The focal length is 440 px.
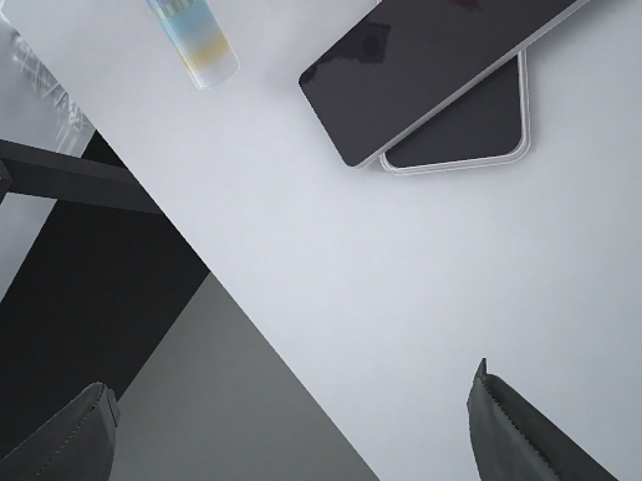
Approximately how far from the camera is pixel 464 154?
0.230 m

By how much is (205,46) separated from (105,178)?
19.42 inches

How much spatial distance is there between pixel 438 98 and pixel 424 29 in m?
0.041

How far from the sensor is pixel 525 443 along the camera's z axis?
74mm

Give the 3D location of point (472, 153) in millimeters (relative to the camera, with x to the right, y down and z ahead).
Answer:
(78, -45, 228)

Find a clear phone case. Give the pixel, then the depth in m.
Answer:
(525, 143), 0.216 m

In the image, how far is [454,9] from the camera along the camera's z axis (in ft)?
0.748

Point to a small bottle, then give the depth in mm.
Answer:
(210,71), 261 mm

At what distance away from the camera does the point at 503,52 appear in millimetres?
216

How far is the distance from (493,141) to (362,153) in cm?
6.8

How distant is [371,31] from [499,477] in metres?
0.234

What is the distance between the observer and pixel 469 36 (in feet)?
0.734

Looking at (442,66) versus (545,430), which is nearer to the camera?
(545,430)

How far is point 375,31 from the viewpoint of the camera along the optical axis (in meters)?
0.249

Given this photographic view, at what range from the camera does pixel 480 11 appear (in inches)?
8.73

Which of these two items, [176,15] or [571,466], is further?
[176,15]

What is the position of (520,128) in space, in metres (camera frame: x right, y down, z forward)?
(0.098, -0.056, 0.218)

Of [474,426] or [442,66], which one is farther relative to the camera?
[442,66]

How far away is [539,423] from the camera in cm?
7.8
